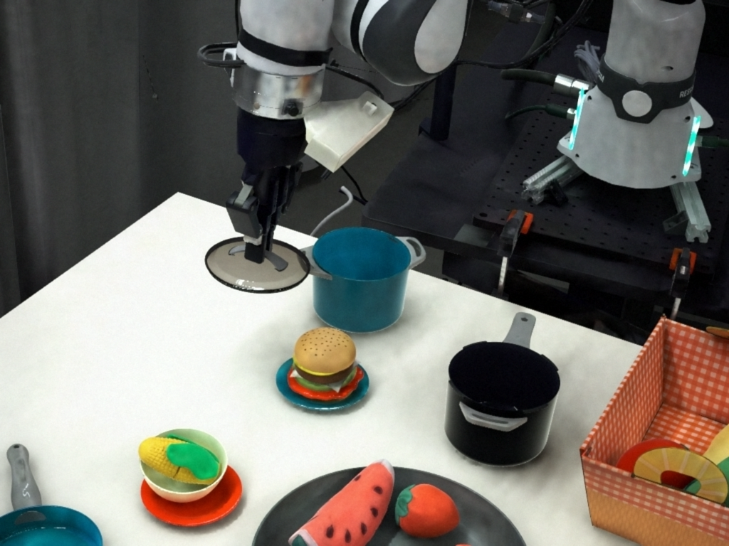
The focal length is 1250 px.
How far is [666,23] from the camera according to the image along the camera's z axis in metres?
1.473

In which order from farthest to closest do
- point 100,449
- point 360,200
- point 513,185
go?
point 360,200, point 513,185, point 100,449

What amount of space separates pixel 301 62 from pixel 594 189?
61.5cm

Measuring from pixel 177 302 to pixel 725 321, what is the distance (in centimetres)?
64.7

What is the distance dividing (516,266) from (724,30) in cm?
79.7

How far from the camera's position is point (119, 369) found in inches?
53.31

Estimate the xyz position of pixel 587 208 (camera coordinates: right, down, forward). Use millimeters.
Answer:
(289, -83, 1618)

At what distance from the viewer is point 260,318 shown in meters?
1.452

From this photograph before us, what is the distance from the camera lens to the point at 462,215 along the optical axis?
1.605 m

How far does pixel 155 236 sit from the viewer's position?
158.6cm

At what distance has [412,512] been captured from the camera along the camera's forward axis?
1141mm

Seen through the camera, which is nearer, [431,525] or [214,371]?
[431,525]

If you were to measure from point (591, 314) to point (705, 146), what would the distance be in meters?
0.295

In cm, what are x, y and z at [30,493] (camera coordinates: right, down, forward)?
(-30.9, 20.4, 115.6)

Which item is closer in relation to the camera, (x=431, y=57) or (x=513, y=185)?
(x=431, y=57)

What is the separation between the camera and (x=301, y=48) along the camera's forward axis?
117.3 cm

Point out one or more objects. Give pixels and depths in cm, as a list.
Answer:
- watermelon slice [359,510]: 112.6 cm
- toy hamburger [329,368]: 129.3 cm
- black pot [500,416]: 121.6 cm
- yellow corn [198,464]: 117.2 cm
- lid [226,258]: 132.5 cm
- teal pot [349,276]: 151.3 cm

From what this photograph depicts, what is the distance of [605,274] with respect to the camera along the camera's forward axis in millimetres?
1511
